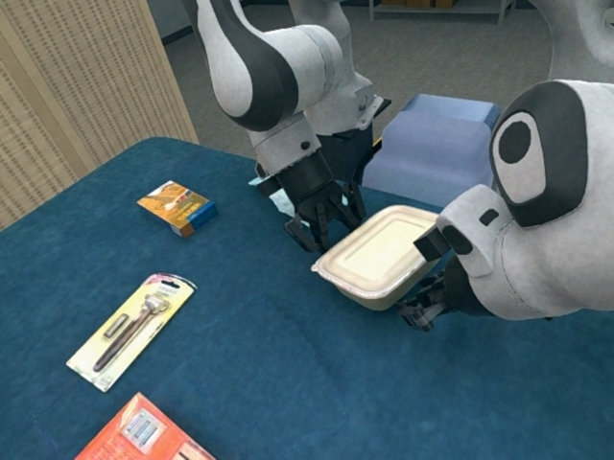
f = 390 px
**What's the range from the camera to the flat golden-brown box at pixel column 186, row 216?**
approx. 74.3 cm

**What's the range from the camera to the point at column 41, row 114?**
approx. 114.0 cm

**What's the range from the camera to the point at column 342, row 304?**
approx. 58.1 cm

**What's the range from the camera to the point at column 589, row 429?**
approx. 41.9 cm

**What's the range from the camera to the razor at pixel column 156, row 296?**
approx. 63.6 cm

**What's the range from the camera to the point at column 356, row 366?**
approx. 50.7 cm

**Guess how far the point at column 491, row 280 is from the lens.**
approx. 34.1 cm

